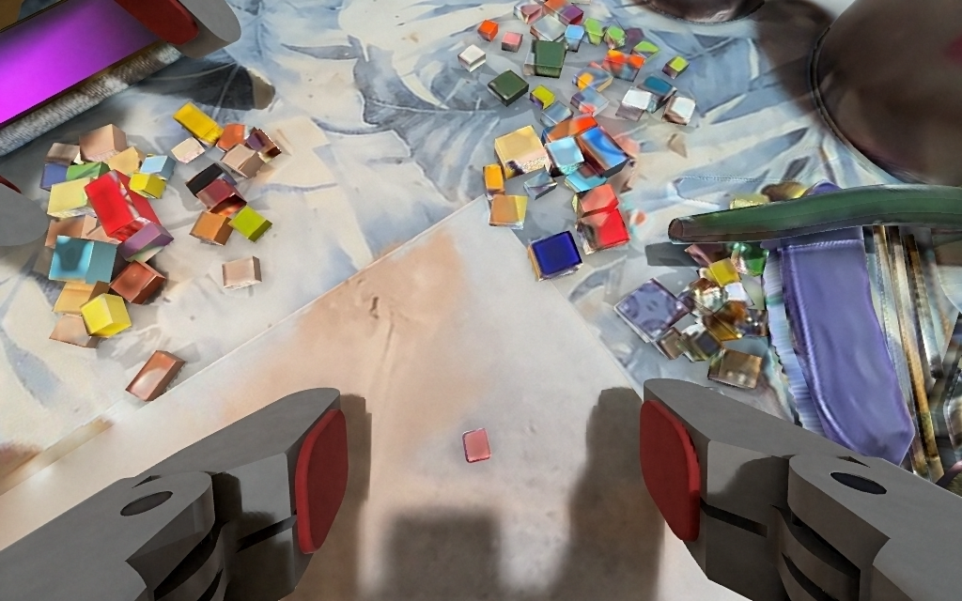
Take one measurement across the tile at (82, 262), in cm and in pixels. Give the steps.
True size ≈ 2.3 cm
Edges: (80, 283), (86, 238)
Apparent size = √((86 - 80)² + (283 - 238)²) = 45 px
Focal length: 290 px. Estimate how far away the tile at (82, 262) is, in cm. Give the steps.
Depth = focal length × true size / apparent size = 290 × 2.3 / 45 = 14.8 cm
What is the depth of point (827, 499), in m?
0.047
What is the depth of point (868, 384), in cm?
12.4
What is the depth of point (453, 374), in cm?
14.1
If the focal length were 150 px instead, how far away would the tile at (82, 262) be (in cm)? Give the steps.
Depth = focal length × true size / apparent size = 150 × 2.3 / 45 = 7.7 cm
